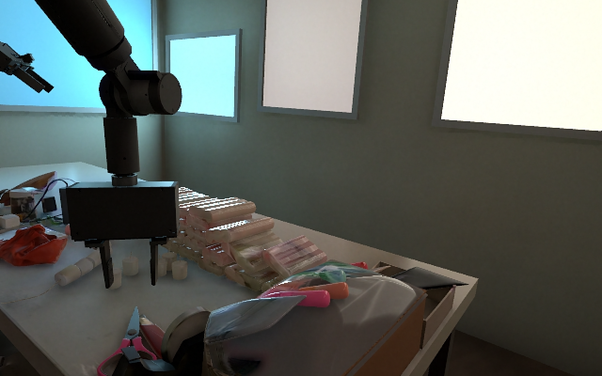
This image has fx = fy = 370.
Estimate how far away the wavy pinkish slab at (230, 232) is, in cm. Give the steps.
Actual span ≈ 18.6 cm
Edge pixels: (206, 238), (273, 222)
Span in the image = √((273 − 206)² + (238 − 222)²) = 69 px
Depth = focal length × actual span ÷ span in the image = 370 × 18.6 ÷ 69 = 99.7 cm
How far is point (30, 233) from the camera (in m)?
1.017
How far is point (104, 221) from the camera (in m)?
0.580
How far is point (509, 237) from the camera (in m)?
1.892
